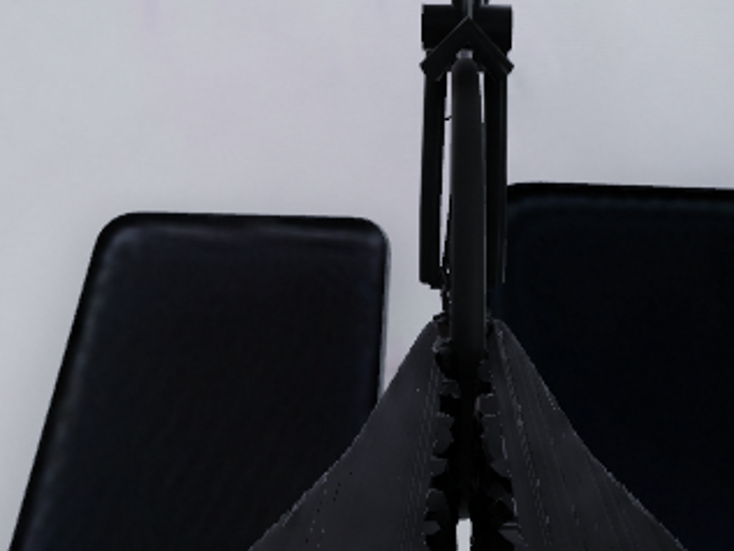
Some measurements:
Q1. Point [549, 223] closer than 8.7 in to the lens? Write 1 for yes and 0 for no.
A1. 1

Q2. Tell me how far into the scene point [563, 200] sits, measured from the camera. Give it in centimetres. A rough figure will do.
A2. 15 cm

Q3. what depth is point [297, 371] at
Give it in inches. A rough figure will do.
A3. 7 in

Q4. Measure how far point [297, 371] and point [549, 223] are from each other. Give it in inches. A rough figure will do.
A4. 3 in

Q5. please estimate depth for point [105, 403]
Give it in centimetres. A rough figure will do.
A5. 17 cm

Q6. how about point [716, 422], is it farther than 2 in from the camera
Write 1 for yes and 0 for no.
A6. 1

